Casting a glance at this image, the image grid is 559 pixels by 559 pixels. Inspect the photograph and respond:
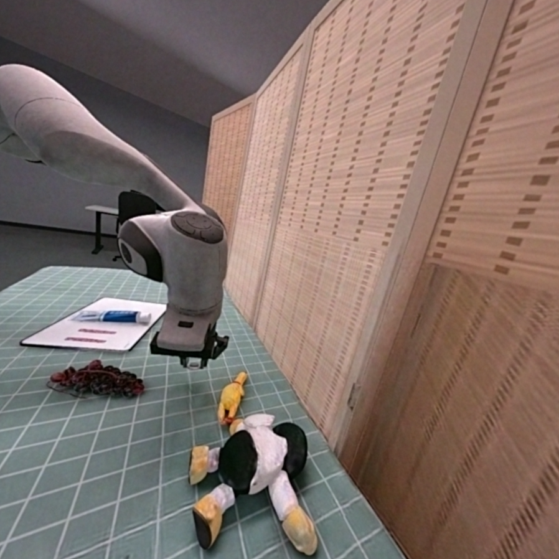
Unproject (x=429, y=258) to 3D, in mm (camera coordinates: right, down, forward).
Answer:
(220, -33, 289)

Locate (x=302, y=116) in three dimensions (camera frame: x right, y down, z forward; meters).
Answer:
(0.074, -0.486, 0.606)

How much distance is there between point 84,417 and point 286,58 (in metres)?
1.12

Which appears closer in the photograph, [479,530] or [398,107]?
[479,530]

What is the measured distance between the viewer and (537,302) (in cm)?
19.5

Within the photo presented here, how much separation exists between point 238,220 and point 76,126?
0.75 m

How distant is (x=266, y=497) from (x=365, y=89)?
0.74 metres

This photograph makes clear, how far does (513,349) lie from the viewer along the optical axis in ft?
0.69

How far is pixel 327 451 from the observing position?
0.41 meters

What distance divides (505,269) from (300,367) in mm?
452

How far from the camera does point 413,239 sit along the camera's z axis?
0.31 meters

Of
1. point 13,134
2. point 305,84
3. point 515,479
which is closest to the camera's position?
point 515,479

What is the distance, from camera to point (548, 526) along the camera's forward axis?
18.4 cm

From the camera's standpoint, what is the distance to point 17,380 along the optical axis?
450 mm

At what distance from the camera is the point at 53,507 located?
0.951 ft

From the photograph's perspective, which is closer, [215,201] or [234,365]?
[234,365]

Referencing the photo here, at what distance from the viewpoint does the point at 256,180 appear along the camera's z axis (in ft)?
2.96
